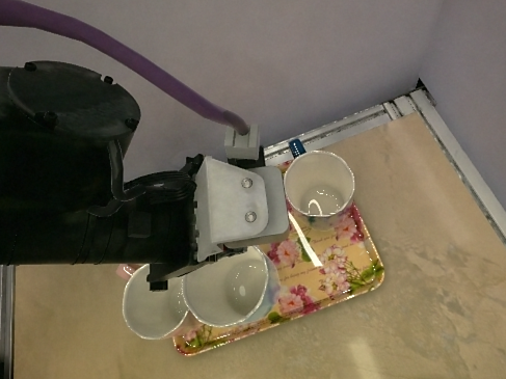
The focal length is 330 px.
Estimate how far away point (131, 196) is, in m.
0.172
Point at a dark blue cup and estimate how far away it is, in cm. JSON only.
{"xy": [312, 193], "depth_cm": 49.6}
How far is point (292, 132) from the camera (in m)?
0.599
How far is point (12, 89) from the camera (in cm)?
13.9
